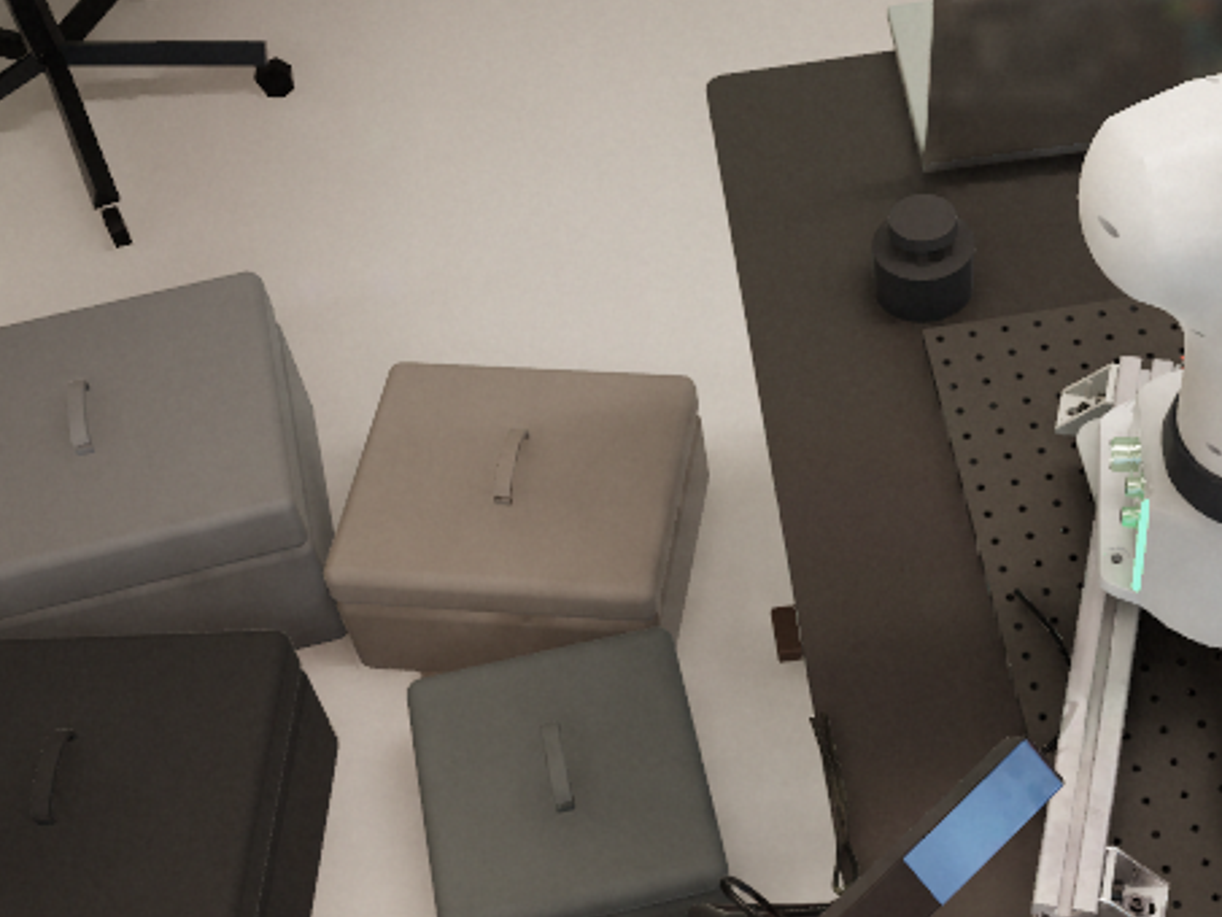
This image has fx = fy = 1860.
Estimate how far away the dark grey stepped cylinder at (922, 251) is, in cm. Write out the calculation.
Actual size ≈ 9.7 cm
Edge pixels: (922, 194), (922, 322)
Apparent size = 322 - 194 = 128 px
Distance = focal length · actual size / apparent size = 1860 · 9.7 / 128 = 141.0 cm
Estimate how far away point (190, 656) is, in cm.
197.0
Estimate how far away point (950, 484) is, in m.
1.375
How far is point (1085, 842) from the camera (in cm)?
114.7
